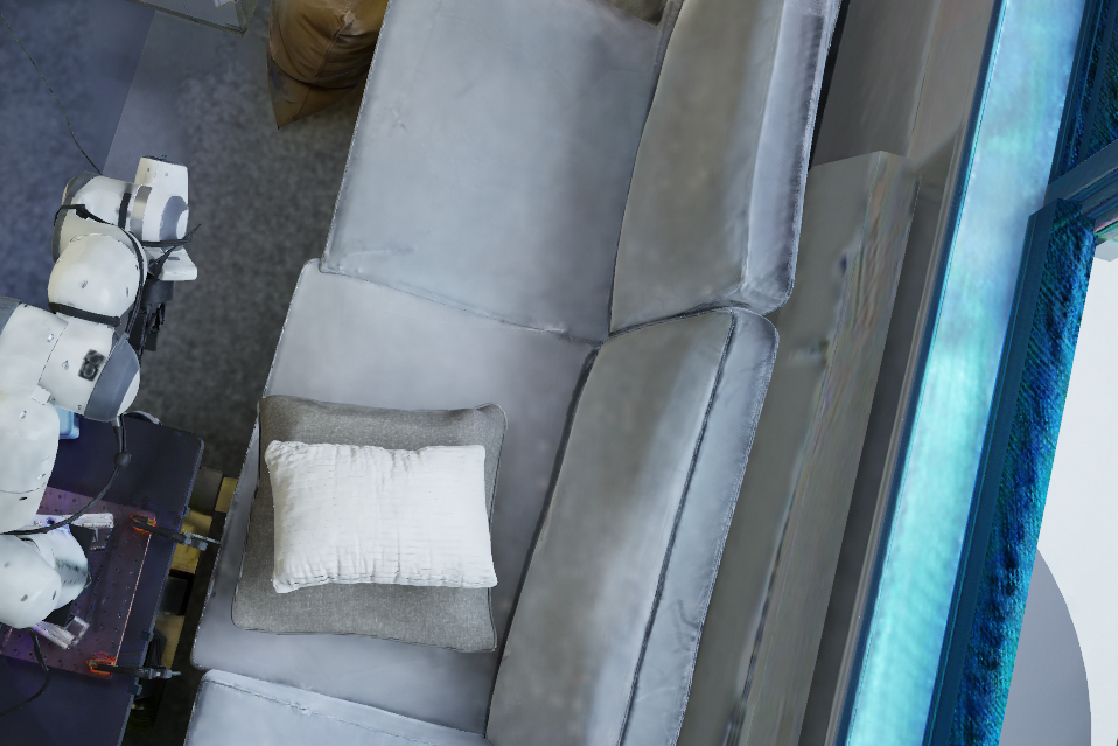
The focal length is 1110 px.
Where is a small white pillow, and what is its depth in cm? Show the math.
Location: (318, 537)
Endpoints: (274, 516), (486, 511)
Size in the image = sqrt((486 - 274)^2 + (516 - 511)^2) = 212 px
Actual size: about 38.9 cm
Distance = focal length * actual size / size in the image = 1110 * 38.9 / 212 = 203.7 cm
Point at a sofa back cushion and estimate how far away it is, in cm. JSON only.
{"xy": [745, 51], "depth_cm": 209.2}
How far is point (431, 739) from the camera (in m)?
2.21
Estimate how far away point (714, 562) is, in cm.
195.5
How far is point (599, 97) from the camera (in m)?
2.48
